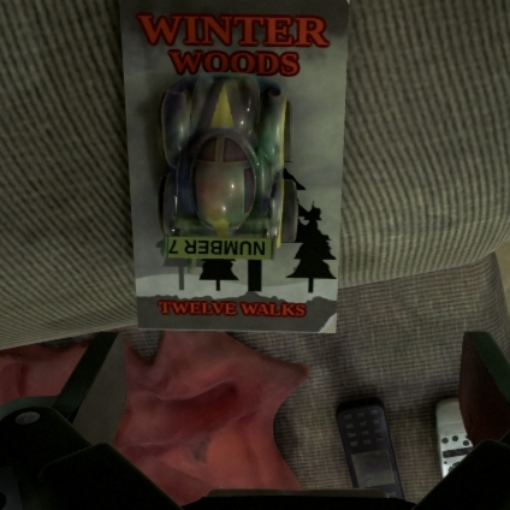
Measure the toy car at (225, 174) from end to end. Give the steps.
Real size ≈ 8.3 cm
Opposite edges: (219, 72), (230, 258)
Size in the image = sqrt((230 - 219)^2 + (258 - 72)^2) = 186 px
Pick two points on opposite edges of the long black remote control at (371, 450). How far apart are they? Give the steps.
Real size ≈ 5.3 cm
Opposite edges: (345, 457), (393, 446)
Size in the image = sqrt((393 - 345)^2 + (457 - 446)^2) = 49 px
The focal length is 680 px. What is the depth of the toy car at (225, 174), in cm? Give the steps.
Depth = focal length * real size / size in the image = 680 * 8.3 / 186 = 30.3 cm
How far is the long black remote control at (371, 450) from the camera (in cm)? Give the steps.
Depth = focal length * real size / size in the image = 680 * 5.3 / 49 = 73.6 cm
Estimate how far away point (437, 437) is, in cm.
72.7
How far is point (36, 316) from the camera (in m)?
0.437
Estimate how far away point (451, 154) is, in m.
0.360
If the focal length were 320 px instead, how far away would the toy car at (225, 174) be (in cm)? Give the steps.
Depth = focal length * real size / size in the image = 320 * 8.3 / 186 = 14.3 cm
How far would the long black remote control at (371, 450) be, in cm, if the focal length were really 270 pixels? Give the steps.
Depth = focal length * real size / size in the image = 270 * 5.3 / 49 = 29.2 cm
